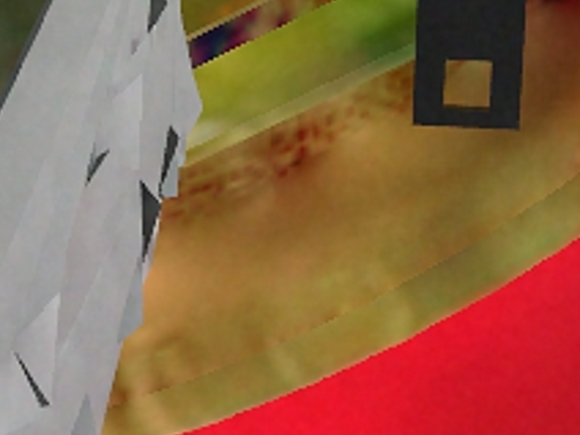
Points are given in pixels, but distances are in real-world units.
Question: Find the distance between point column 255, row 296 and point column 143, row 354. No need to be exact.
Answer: 0.01 meters

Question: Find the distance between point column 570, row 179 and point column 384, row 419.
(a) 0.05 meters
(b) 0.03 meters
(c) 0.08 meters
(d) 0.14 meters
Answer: a

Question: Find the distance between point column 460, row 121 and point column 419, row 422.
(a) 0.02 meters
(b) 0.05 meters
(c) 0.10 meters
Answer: b

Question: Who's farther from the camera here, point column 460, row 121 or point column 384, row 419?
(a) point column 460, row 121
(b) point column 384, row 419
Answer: b

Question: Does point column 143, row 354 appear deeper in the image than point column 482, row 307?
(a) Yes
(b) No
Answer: b

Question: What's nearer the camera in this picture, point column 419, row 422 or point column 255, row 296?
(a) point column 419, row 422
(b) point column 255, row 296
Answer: b

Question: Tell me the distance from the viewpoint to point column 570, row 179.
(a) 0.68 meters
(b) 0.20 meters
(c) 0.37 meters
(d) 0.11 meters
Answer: d

